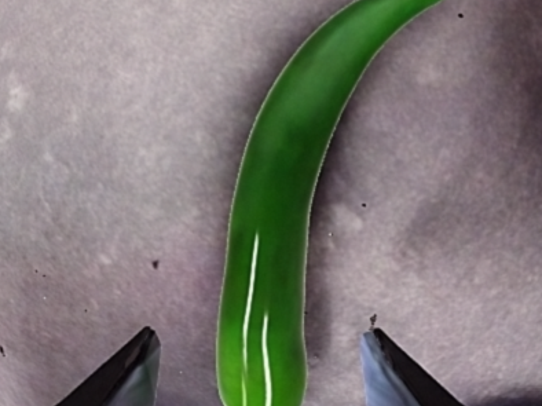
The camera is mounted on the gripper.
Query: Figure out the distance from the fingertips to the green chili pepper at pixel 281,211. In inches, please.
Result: 1.4 in
